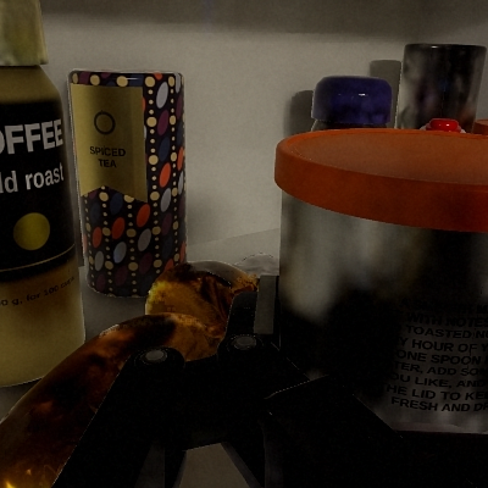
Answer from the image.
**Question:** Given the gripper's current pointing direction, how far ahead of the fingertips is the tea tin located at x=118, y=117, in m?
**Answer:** Estimated 0.175 metres.

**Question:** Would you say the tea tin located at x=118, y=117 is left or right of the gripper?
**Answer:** Left, I think.

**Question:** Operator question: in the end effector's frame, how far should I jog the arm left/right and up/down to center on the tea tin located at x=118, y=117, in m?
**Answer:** The gripper should go 0.139 metres left and 0.035 metres up.

